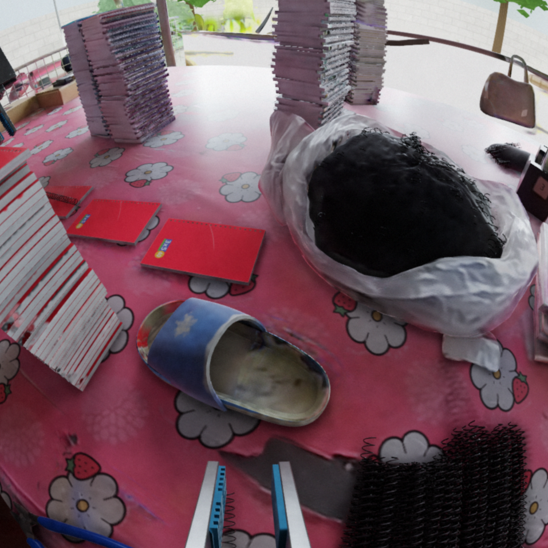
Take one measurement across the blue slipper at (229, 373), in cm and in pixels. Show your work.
Real size ≈ 7.7 cm
Edges: (214, 407), (255, 317)
Apparent size = √((255 - 214)² + (407 - 317)²) = 99 px
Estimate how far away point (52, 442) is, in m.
0.20
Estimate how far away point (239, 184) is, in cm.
43.5
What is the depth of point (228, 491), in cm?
18.4
